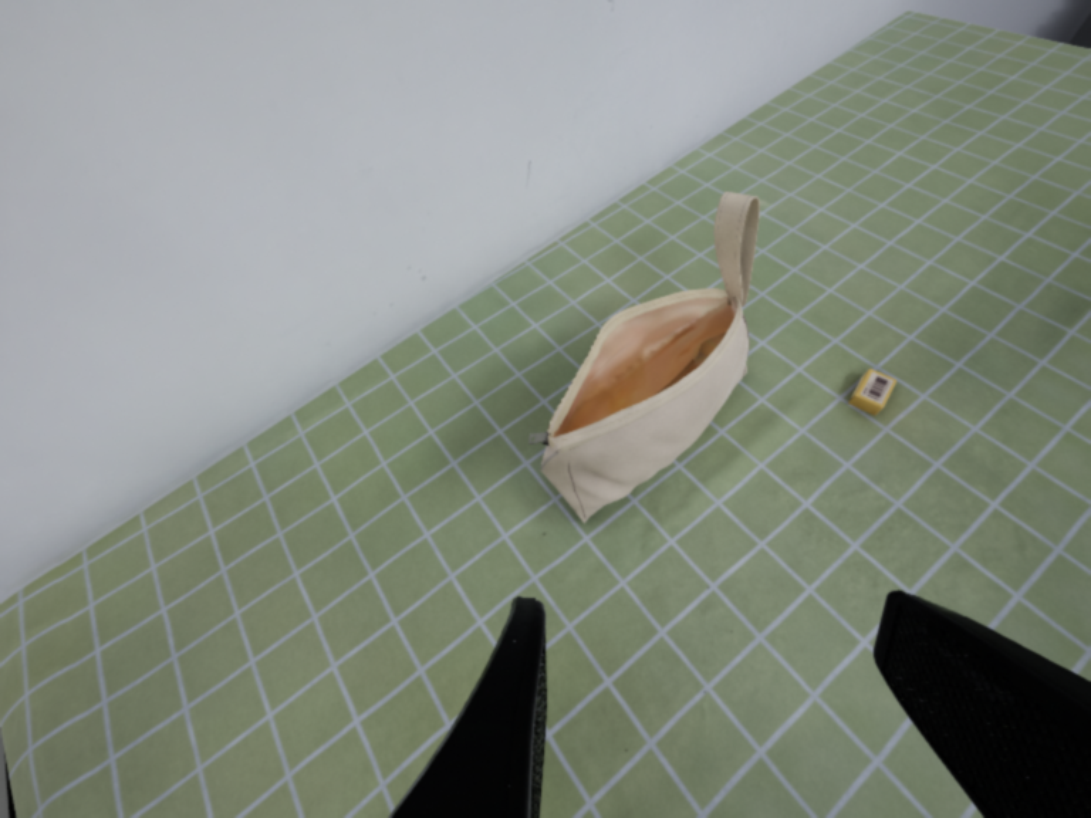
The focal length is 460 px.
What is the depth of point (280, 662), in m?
0.32
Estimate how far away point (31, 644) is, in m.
0.34
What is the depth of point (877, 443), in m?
0.35
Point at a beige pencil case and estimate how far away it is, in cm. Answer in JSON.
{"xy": [635, 395], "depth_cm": 38.1}
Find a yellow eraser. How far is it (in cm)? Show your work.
Position in the image: (871, 396)
Endpoints: (863, 410), (881, 373)
Span in pixels = √((881 - 863)² + (410 - 373)²) = 41 px
Real span ≈ 3.5 cm
Depth = focal length × real span / span in pixels = 460 × 3.5 / 41 = 39.3 cm
